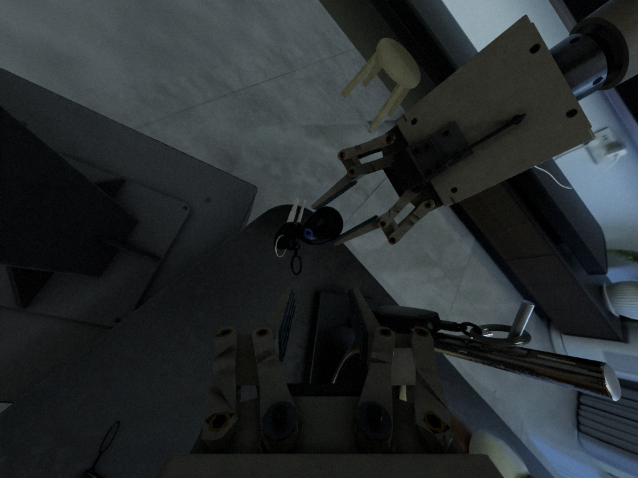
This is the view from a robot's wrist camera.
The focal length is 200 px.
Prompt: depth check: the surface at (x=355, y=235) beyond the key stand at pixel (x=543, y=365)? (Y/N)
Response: Y.

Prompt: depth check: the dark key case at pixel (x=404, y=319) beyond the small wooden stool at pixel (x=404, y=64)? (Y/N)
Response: N.

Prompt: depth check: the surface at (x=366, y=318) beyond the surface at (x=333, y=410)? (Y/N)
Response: Y.

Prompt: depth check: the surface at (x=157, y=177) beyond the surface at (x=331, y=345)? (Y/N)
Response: Y.

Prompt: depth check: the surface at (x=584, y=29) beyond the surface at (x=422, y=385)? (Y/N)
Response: Y.

